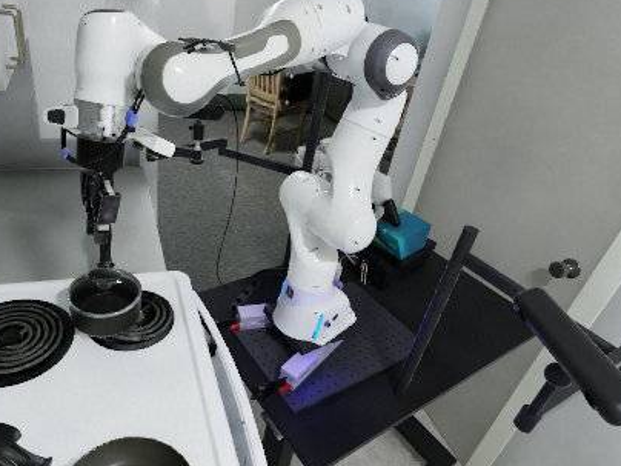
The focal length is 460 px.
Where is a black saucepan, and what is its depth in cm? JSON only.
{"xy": [126, 319], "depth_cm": 93.1}
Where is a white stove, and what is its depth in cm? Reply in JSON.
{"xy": [260, 462], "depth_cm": 82.5}
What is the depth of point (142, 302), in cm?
107.1
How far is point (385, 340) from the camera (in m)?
1.252
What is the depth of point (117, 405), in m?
0.822
